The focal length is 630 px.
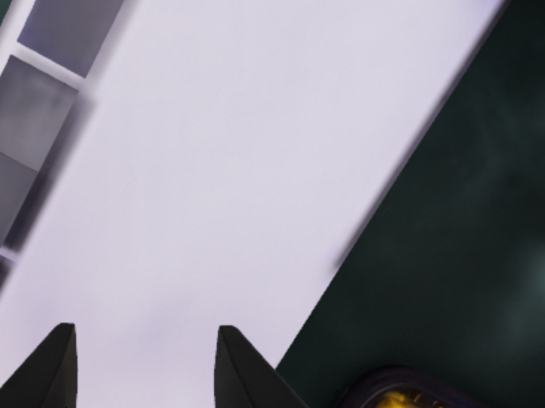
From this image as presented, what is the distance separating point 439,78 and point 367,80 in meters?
0.016

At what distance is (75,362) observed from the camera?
0.353ft

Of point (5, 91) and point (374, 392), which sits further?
point (374, 392)

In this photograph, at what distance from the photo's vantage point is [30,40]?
127mm

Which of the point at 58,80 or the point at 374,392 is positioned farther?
the point at 374,392

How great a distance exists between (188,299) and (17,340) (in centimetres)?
4.2

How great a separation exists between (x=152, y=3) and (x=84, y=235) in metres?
0.053

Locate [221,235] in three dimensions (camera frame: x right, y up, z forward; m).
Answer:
(-0.012, -0.007, 0.146)

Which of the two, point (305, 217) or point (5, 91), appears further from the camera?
point (305, 217)

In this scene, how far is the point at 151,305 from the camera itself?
14.7 centimetres

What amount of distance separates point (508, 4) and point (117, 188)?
0.306 feet

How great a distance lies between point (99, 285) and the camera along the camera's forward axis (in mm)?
143

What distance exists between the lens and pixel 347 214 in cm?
15.2

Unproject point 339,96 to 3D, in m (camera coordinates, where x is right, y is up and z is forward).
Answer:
(0.014, 0.024, 0.145)

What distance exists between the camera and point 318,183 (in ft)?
0.488

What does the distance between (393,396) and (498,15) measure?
0.090 meters

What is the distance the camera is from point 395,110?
0.149 m

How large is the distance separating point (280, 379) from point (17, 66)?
3.41 inches

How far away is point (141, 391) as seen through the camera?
0.151 m

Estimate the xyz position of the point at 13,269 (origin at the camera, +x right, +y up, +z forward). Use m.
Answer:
(-0.060, -0.015, 0.138)

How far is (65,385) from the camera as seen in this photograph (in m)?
0.093
